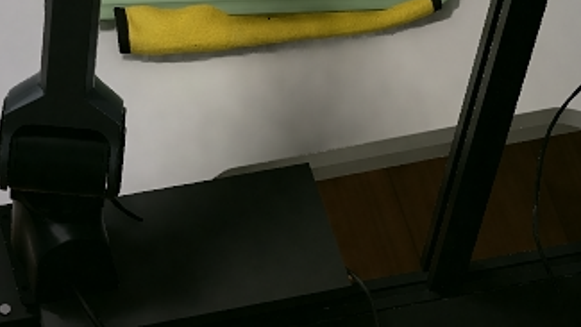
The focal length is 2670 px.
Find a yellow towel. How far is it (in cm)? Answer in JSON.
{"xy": [151, 24], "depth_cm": 237.2}
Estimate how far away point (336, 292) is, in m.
2.18
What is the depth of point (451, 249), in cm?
219.9
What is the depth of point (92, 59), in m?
2.02
